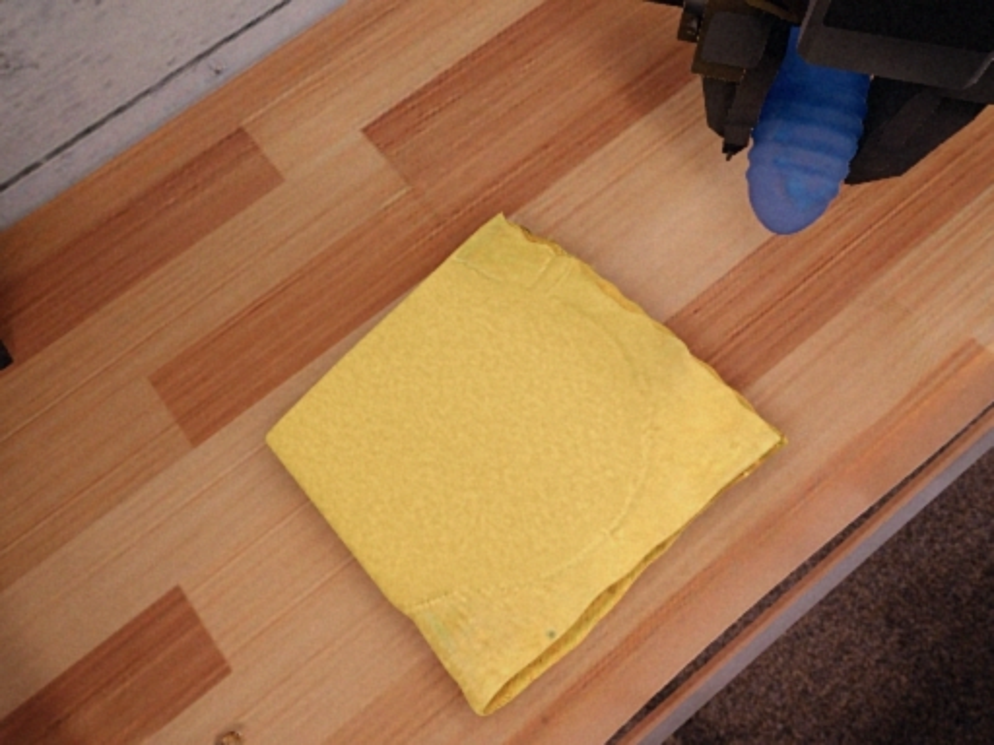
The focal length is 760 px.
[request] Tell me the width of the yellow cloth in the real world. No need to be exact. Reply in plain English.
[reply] That'd be about 11 centimeters.
